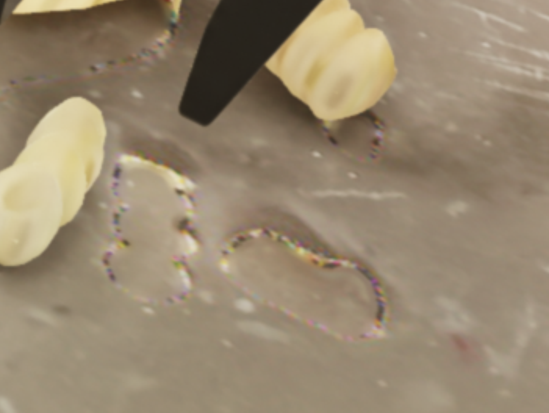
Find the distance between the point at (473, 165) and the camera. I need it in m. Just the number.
0.503

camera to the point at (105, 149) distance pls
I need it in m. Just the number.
0.479

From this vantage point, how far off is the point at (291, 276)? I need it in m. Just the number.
0.472

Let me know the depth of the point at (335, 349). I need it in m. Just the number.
0.463

